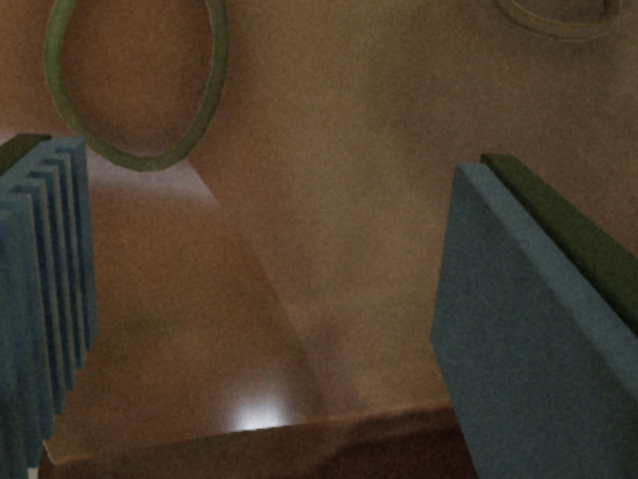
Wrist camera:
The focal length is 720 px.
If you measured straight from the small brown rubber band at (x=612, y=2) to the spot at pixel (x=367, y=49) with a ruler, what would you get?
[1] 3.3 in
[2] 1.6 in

[2]

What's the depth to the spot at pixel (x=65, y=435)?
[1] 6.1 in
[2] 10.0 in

[1]

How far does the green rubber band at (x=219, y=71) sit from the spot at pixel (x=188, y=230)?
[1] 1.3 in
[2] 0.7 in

[1]

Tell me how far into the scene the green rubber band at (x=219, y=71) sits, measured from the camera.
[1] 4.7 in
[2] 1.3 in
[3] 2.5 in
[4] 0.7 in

[1]

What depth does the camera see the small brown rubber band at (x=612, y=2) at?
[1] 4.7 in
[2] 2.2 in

[1]

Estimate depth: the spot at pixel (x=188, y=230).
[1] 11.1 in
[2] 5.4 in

[2]

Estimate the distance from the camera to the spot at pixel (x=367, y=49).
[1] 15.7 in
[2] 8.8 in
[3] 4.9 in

[3]

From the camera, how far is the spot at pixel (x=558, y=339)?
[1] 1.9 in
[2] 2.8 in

[1]

